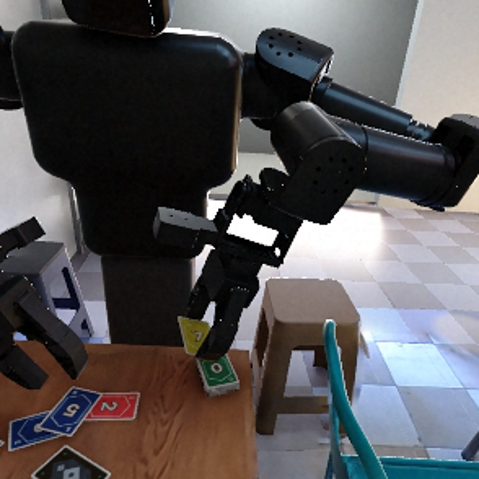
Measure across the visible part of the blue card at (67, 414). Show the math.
True span ≈ 7.9 cm
Endpoints: (52, 433), (89, 390)
Apparent span = √((89 - 52)² + (433 - 390)²) = 57 px
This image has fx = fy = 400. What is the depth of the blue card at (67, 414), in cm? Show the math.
Distance = focal length · true span / apparent span = 400 · 7.9 / 57 = 55.4 cm
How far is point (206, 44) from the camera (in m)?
0.559
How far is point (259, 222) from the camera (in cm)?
49.7
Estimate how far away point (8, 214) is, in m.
1.733
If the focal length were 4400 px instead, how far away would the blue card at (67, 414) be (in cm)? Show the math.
Distance = focal length · true span / apparent span = 4400 · 7.9 / 57 = 609.8 cm
